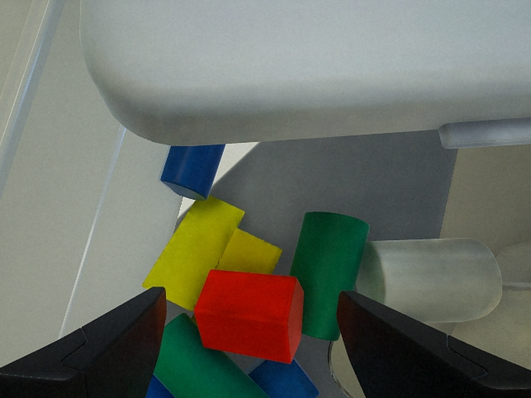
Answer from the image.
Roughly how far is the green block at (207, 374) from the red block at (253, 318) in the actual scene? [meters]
roughly 0.038 meters
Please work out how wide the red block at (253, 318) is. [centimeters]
Somewhere near 4.8 centimeters.
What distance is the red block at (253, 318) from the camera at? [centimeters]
It's 13.2 centimeters away.
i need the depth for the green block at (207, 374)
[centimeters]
Roughly 14.8 centimeters.
